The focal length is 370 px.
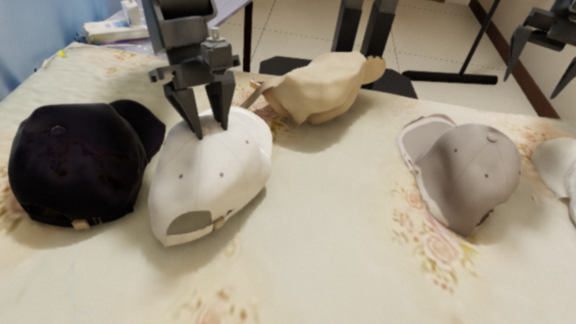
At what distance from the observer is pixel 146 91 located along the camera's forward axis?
2.460 ft

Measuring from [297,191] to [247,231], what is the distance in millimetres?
111

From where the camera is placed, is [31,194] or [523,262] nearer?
[31,194]

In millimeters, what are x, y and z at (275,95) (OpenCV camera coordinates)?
(-24, -124, 680)

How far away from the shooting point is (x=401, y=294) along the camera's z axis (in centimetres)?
49.1

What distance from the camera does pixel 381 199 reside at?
1.999 feet

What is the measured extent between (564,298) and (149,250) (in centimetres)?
58.4

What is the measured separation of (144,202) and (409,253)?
15.85 inches

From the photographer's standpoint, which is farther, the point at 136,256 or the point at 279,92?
the point at 279,92

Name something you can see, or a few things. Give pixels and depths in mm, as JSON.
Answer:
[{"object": "beige cap", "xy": [328, 80], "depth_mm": 622}, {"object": "white cap", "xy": [225, 165], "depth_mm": 456}, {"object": "black cap", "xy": [77, 170], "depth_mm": 464}, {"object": "grey cap", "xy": [491, 167], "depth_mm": 546}]

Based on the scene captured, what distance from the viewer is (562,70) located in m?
1.731

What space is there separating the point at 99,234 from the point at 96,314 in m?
0.113

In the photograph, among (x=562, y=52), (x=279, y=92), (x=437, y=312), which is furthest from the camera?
(x=562, y=52)

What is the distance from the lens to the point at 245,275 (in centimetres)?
48.7

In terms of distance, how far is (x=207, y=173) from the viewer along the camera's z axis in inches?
17.66

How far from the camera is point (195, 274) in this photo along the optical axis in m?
0.481

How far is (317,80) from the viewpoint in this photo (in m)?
0.620

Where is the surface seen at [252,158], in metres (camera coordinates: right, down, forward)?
(-0.048, -0.004, 0.494)
